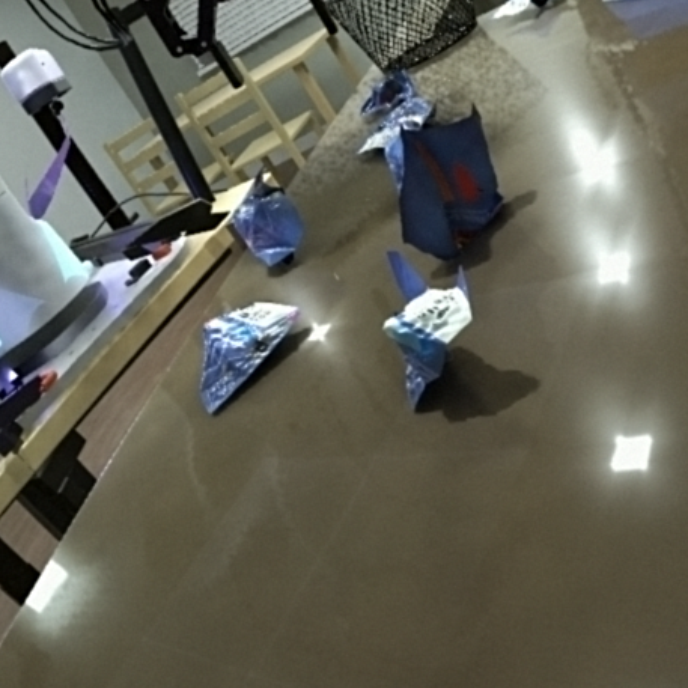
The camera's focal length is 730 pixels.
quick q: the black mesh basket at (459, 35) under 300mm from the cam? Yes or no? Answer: No
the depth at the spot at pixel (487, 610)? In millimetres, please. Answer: 180
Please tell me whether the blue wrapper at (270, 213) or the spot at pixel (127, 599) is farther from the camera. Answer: blue wrapper at (270, 213)
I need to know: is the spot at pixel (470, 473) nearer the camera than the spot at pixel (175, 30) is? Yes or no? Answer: Yes
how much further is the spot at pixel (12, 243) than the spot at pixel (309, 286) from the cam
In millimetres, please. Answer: 310
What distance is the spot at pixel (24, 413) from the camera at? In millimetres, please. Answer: 657
